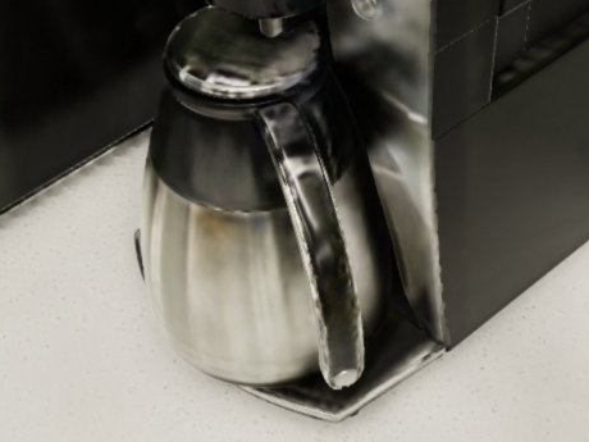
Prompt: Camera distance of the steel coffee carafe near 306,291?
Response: 0.555m from the camera.

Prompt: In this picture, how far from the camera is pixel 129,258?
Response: That's 0.705m.

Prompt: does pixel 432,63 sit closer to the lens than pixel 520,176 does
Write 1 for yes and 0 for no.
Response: 1

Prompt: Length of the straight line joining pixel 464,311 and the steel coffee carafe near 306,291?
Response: About 0.113m, straight-line.

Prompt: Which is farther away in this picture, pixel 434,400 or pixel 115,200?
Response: The more distant is pixel 115,200.

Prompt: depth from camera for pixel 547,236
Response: That's 0.636m.

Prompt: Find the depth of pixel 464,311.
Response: 0.613m or so.

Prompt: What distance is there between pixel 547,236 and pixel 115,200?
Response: Approximately 0.308m.

